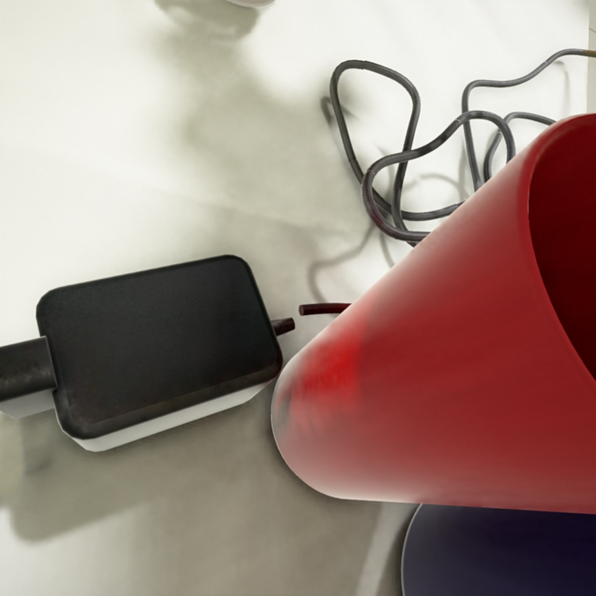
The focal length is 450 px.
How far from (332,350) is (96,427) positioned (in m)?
0.06

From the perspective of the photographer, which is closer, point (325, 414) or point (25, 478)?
point (325, 414)

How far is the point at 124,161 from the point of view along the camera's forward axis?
0.644ft

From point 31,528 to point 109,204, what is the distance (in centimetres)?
11.9

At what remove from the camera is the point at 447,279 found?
0.07 metres

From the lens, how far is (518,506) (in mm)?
81

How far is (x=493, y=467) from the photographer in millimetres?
72

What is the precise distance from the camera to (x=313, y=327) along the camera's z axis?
195 millimetres

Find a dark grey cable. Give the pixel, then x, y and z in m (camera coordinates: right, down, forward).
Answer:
(406, 235), at (0.043, -0.025, 0.178)

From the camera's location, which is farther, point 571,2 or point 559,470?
point 571,2

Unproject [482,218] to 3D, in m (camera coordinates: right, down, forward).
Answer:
(0.027, -0.012, 0.066)

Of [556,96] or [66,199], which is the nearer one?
[66,199]

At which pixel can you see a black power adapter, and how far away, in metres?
(215, 331), 0.134 metres

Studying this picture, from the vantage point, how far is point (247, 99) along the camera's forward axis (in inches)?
9.12

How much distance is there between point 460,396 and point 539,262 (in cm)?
5.9

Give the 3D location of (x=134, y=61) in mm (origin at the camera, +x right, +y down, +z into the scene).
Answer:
(-79, -114, 218)

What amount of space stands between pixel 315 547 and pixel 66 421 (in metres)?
0.10

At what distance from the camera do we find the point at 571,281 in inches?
4.30

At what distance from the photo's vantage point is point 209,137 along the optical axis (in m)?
0.21
